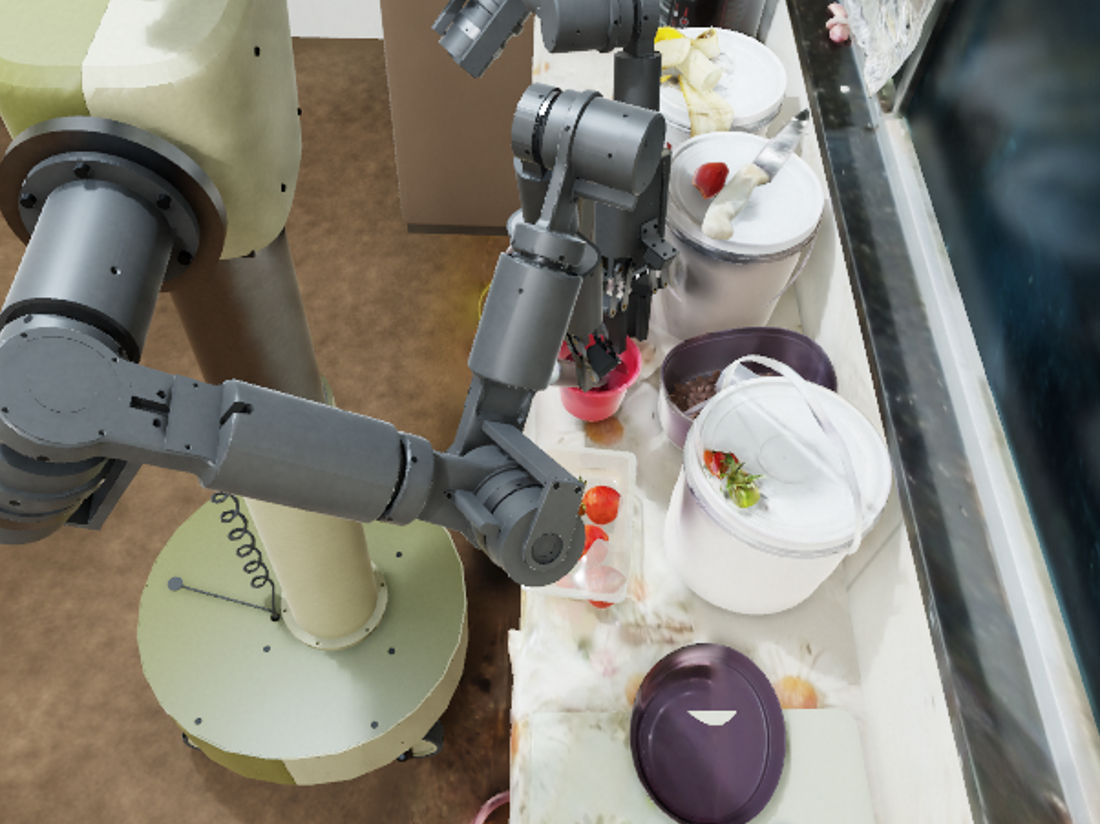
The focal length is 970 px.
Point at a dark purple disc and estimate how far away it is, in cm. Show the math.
Pixel: (687, 760)
Edges: (630, 738), (785, 738)
Apparent size = 785 - 630 = 155 px
Physical size ≈ 14.3 cm
Distance from the camera = focal length · physical size / apparent size = 970 · 14.3 / 155 = 89.5 cm
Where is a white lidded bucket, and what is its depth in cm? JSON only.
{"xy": [704, 536], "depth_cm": 91.3}
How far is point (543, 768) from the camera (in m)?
0.899
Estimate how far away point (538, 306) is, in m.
0.717
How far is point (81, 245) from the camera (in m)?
0.657
